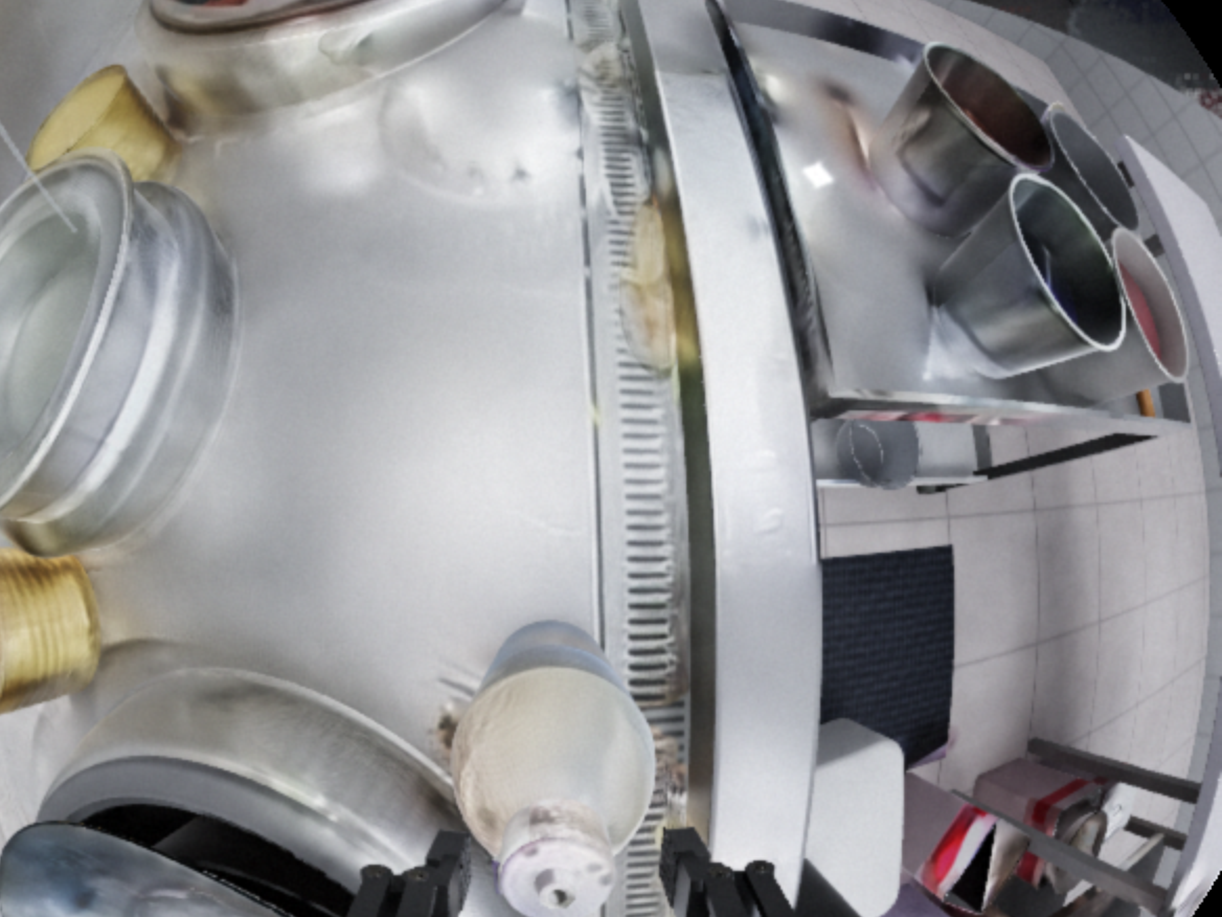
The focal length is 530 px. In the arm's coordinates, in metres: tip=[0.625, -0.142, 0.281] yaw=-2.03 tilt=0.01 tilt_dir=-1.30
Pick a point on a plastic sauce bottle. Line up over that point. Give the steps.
Plastic sauce bottle: pixel (532, 704)
Going straight down, the gripper lands at: (555, 668)
Offset right in the image ~ -0.011 m
Offset up in the image ~ 0.030 m, after correcting for the viewing angle (in raw pixels, the point is below the landing spot)
Image right, in the arm's axes = (cos(yaw), sin(yaw)) = (cos(-2.03), sin(-2.03)) = (-0.443, -0.896)
Image up, in the arm's axes = (-sin(yaw), cos(yaw)) = (0.896, -0.443)
Move = offset right * image right + offset up * image up = -0.011 * (-0.443, -0.896) + 0.030 * (0.896, -0.443) = (0.032, -0.003) m
Target = tip + move = (0.625, -0.142) + (0.032, -0.003) = (0.657, -0.145) m
Length of the move = sqrt(0.032**2 + (-0.003)**2) = 0.032 m
Lined up to begin with (within 0.02 m)? 0.032 >= 0.02, so no
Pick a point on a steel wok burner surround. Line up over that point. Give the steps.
Steel wok burner surround: pixel (335, 748)
Going straight down, the gripper lands at: (555, 668)
Offset right in the image ~ -0.162 m
Offset up in the image ~ -0.062 m
Image right, in the arm's axes = (cos(yaw), sin(yaw)) = (cos(-2.03), sin(-2.03)) = (-0.443, -0.896)
Image up, in the arm's axes = (-sin(yaw), cos(yaw)) = (0.896, -0.443)
Move = offset right * image right + offset up * image up = -0.162 * (-0.443, -0.896) + (-0.062) * (0.896, -0.443) = (0.016, 0.173) m
Target = tip + move = (0.625, -0.142) + (0.016, 0.173) = (0.641, 0.031) m
Length of the move = sqrt(0.016**2 + 0.173**2) = 0.174 m
Lined up to begin with (within 0.02 m)? 0.174 >= 0.02, so no
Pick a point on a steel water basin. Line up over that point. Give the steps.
Steel water basin: pixel (61, 400)
Going straight down, the gripper lands at: (555, 668)
Offset right in the image ~ -0.348 m
Offset up in the image ~ 0.177 m
Image right, in the arm's axes = (cos(yaw), sin(yaw)) = (cos(-2.03), sin(-2.03)) = (-0.443, -0.896)
Image up, in the arm's axes = (-sin(yaw), cos(yaw)) = (0.896, -0.443)
Move = offset right * image right + offset up * image up = -0.348 * (-0.443, -0.896) + 0.177 * (0.896, -0.443) = (0.313, 0.233) m
Target = tip + move = (0.625, -0.142) + (0.313, 0.233) = (0.938, 0.091) m
Length of the move = sqrt(0.313**2 + 0.233**2) = 0.390 m
Lined up to begin with (within 0.02 m)? 0.390 >= 0.02, so no
